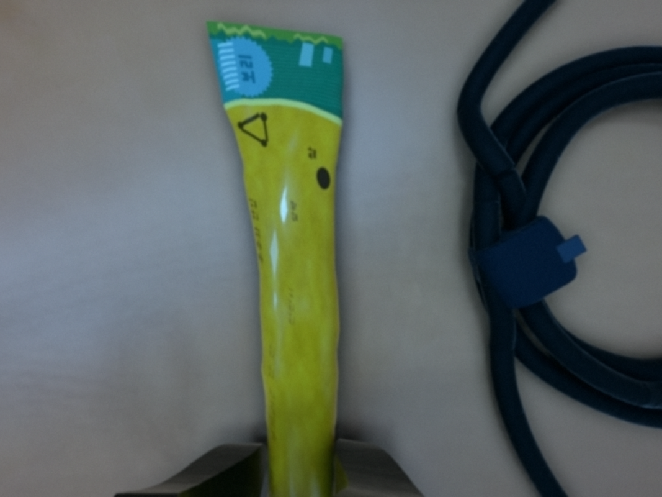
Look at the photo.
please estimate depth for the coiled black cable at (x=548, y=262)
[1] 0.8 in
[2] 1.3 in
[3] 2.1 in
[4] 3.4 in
[3] 2.1 in

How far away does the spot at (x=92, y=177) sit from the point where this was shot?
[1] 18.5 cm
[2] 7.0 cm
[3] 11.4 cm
[2] 7.0 cm

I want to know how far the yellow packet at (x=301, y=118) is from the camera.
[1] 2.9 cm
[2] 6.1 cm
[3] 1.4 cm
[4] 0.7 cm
[2] 6.1 cm

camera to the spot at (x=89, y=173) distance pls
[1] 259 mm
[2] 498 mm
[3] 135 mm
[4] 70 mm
[4] 70 mm

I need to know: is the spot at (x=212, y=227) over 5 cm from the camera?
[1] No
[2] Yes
[2] Yes

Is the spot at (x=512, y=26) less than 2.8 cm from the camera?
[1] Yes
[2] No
[2] No

